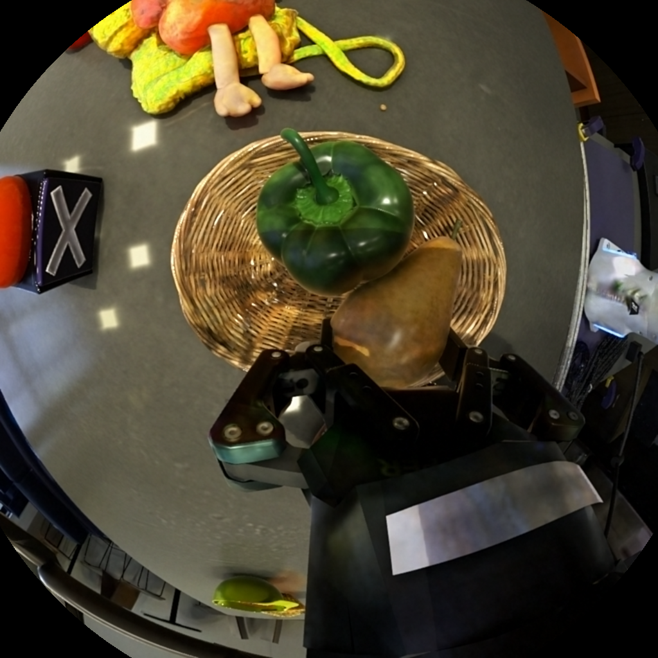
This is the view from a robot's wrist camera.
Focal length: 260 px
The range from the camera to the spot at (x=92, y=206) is 5.8 inches.
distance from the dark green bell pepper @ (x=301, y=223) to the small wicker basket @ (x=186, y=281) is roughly 3.2 inches
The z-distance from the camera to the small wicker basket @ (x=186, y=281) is 5.6 inches.
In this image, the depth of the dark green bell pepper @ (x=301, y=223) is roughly 4.5 inches.
